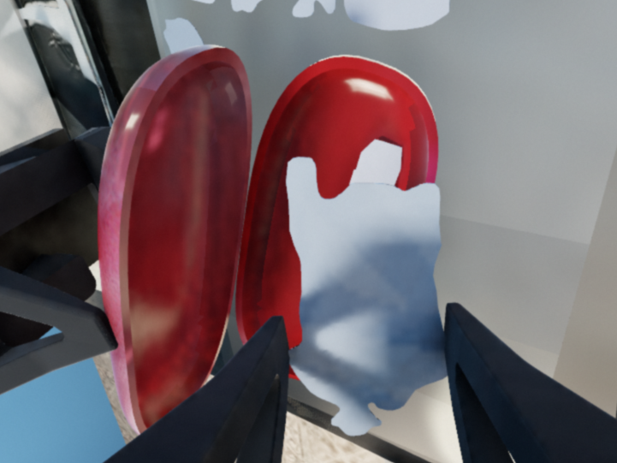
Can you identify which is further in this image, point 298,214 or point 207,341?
point 207,341

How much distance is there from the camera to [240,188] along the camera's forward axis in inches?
7.10

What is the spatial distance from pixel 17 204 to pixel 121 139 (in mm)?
110

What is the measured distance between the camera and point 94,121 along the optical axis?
314mm

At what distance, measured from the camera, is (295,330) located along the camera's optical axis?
0.248m

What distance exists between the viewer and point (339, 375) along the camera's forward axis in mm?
124

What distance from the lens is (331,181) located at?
19.1cm

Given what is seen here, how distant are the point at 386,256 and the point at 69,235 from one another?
7.56 inches

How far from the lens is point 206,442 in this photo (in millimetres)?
66

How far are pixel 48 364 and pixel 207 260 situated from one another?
0.069m

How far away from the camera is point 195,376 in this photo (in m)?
0.234

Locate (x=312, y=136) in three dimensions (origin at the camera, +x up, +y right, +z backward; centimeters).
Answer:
(3.6, 0.2, -17.9)

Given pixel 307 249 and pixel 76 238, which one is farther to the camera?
pixel 76 238

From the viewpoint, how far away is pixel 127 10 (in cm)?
26.2

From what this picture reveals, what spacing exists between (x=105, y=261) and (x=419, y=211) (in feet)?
0.274

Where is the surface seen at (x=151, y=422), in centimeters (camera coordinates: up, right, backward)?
(-8.5, -6.9, -20.8)

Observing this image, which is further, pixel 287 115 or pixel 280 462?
pixel 287 115
